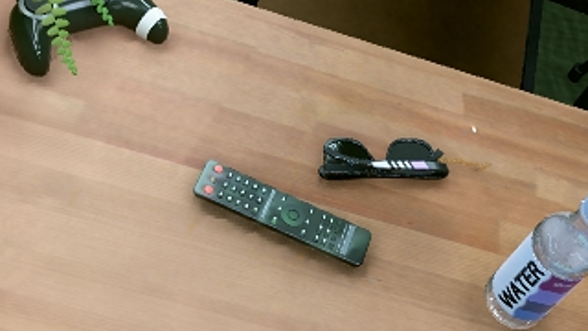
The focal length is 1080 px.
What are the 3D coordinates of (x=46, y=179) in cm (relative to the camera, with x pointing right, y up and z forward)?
(-23.0, -1.3, 102.0)

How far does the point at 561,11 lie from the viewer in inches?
80.86

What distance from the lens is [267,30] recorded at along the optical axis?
3.929 feet

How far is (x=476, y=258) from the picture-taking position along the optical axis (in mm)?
1103

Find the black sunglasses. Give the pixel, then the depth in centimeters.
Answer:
[427, 162], 112.9 centimeters

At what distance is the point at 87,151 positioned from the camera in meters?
1.049

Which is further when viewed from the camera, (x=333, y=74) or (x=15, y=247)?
(x=333, y=74)

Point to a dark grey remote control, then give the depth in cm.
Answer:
(344, 245), 104.6 cm

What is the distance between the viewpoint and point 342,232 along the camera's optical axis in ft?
3.462

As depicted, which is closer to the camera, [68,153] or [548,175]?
[68,153]

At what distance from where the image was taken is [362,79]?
119.6 cm

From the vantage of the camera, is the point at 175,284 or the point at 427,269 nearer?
the point at 175,284

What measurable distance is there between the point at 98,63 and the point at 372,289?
36.0 centimetres

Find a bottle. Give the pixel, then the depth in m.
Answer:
(579,247), 0.954 m

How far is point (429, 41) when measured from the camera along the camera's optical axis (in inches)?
67.28

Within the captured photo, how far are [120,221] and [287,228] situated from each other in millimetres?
158

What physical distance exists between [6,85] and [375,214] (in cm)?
38.6

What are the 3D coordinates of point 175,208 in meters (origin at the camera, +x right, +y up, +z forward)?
(-0.113, -0.041, 1.040)

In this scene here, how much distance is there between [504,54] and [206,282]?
89.5 centimetres

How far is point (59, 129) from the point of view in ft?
3.459
